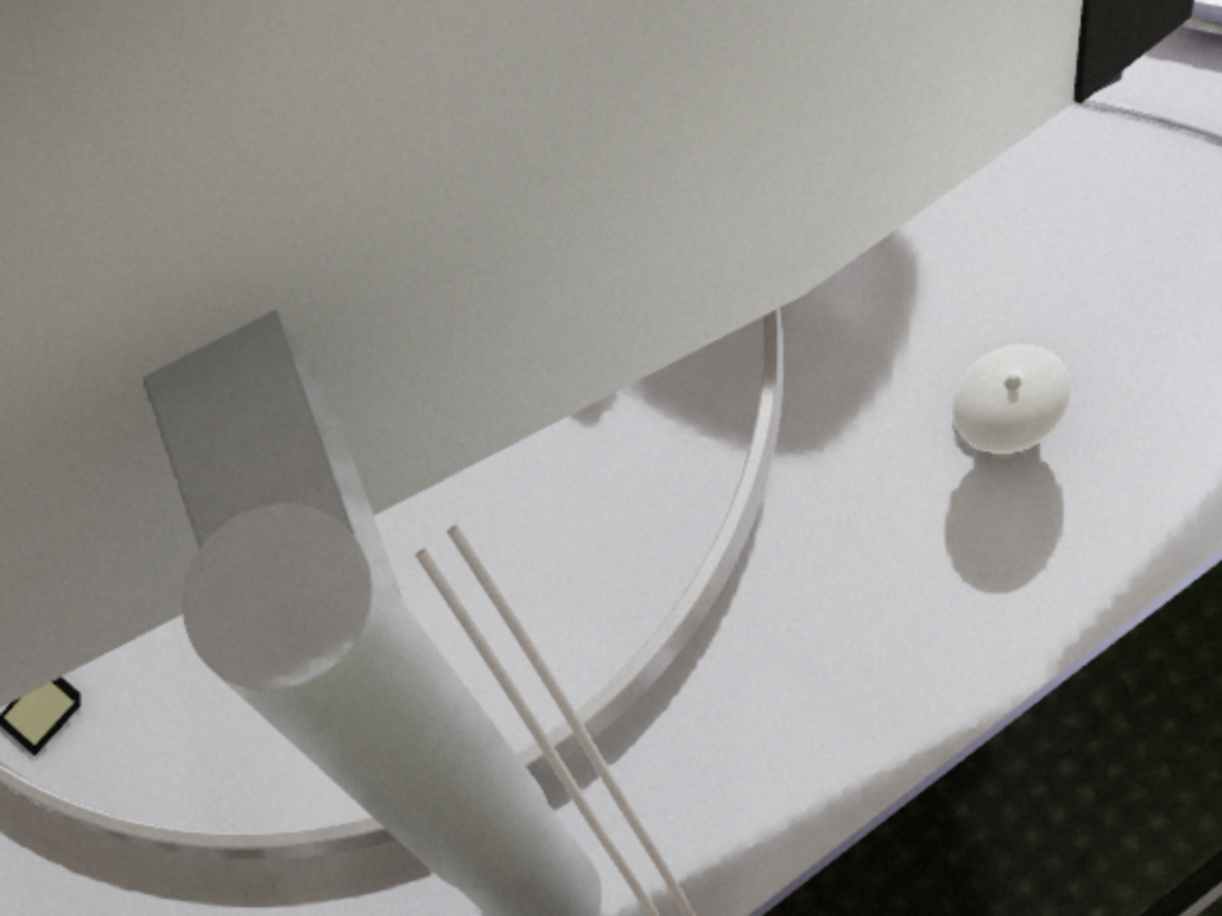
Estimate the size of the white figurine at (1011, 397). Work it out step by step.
Physical size ≈ 5.1 cm
Opposite edges: (965, 444), (1054, 355)
Size in pixels = sqrt((1054 - 965)^2 + (444 - 355)^2) = 126 px
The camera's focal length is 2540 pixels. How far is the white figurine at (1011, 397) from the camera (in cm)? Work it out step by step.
Depth = focal length * physical size / size in pixels = 2540 * 5.1 / 126 = 102.8 cm
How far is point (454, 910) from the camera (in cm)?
103.3
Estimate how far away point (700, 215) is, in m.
0.749
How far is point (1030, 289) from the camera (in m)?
1.084
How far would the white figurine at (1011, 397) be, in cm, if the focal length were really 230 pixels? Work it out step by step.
Depth = focal length * physical size / size in pixels = 230 * 5.1 / 126 = 9.3 cm
